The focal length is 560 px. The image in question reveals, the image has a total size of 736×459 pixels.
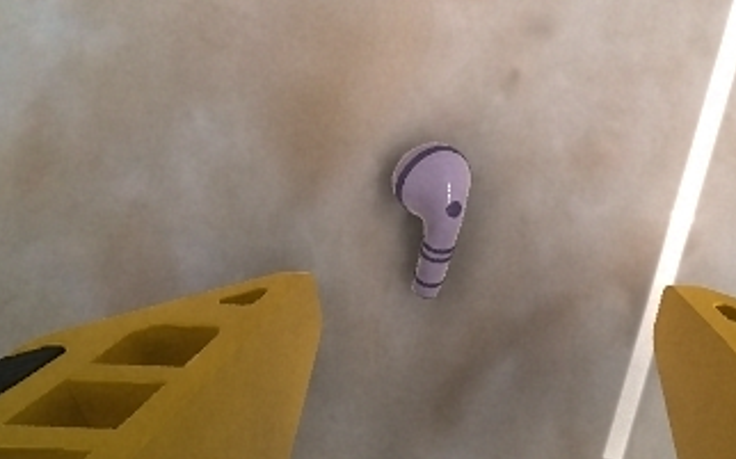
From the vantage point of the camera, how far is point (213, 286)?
0.443 ft

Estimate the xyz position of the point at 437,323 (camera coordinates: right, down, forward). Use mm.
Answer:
(17, 20, 127)

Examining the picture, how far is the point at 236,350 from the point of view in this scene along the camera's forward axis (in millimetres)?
74

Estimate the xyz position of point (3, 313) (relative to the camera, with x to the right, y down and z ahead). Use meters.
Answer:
(-0.077, 0.016, 0.144)

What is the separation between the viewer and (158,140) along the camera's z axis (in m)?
0.133

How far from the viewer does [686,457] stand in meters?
0.082

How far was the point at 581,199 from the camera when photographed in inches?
4.64

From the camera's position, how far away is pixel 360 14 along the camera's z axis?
0.397 ft

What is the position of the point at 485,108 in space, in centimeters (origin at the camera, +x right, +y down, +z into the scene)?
(2.7, -2.7, 11.9)

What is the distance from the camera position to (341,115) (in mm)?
125

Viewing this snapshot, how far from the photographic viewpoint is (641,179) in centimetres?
11.5

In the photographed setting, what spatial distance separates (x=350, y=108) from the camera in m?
0.124

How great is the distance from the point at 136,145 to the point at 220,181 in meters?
0.020

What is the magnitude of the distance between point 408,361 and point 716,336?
7.1 cm
